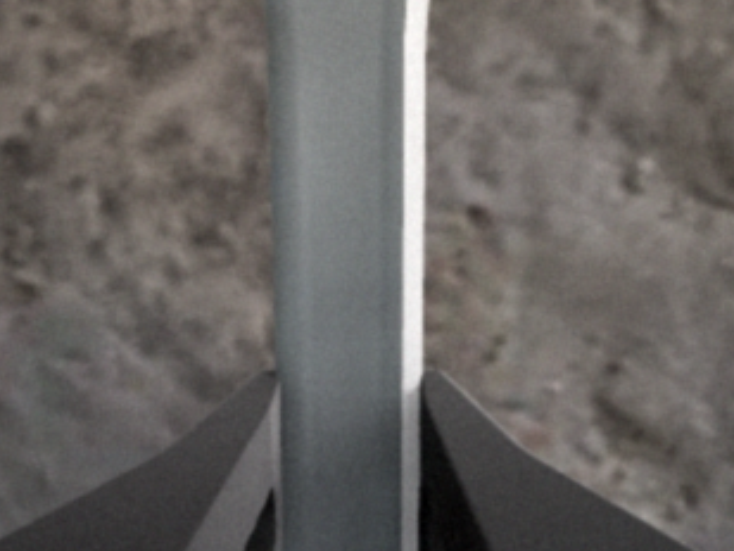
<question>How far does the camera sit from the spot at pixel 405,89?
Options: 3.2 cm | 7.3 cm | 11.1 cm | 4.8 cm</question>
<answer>11.1 cm</answer>
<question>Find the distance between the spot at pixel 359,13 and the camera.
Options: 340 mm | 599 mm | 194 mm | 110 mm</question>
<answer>110 mm</answer>
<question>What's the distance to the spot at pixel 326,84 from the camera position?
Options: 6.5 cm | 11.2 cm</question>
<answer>11.2 cm</answer>
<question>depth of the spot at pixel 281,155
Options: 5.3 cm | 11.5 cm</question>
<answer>11.5 cm</answer>
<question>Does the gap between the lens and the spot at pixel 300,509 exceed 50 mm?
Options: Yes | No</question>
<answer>Yes</answer>
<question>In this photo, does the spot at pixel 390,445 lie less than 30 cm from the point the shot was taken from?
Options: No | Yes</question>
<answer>Yes</answer>
